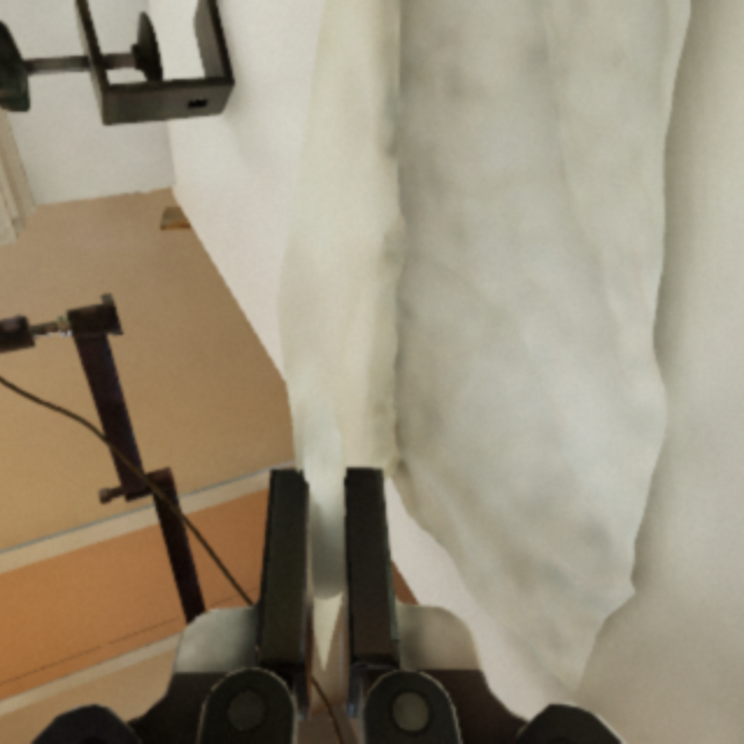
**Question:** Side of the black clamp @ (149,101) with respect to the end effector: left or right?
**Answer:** left

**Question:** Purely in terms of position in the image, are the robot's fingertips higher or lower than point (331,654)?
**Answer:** higher

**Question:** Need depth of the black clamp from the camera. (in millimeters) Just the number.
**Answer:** 324

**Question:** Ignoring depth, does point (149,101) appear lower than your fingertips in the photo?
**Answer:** no

